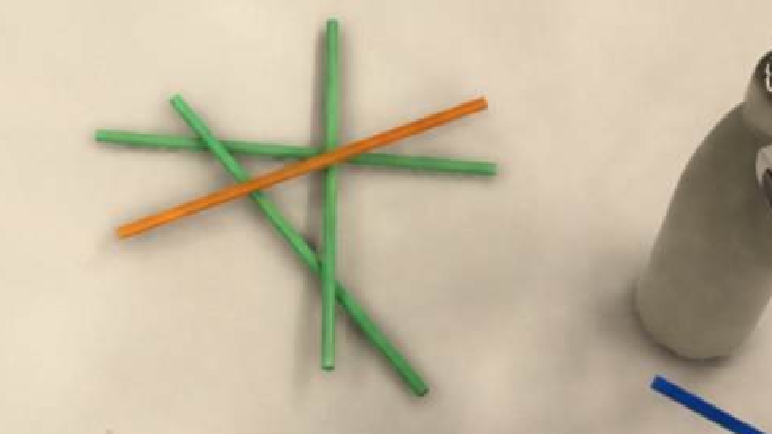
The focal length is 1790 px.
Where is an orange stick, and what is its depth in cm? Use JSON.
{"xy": [158, 220], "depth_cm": 109.6}
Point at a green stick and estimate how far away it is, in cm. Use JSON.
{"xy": [328, 298], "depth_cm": 106.0}
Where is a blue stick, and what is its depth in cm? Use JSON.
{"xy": [701, 407], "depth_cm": 95.5}
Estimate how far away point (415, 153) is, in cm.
113.3
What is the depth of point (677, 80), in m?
1.151
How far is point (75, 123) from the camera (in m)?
1.160
